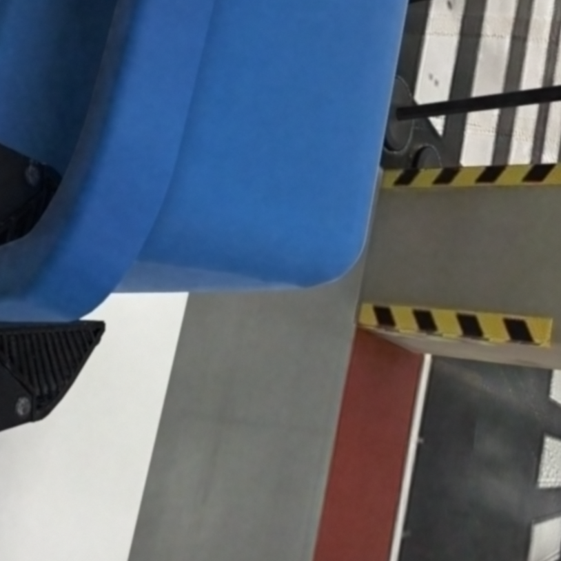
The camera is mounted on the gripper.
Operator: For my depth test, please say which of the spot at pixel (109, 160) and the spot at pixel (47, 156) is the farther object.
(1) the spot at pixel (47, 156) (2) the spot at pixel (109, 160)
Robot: (1)
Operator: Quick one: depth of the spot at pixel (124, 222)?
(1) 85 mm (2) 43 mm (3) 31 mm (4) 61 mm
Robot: (1)
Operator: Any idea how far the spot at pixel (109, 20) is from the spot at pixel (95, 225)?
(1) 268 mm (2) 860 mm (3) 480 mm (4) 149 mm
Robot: (1)
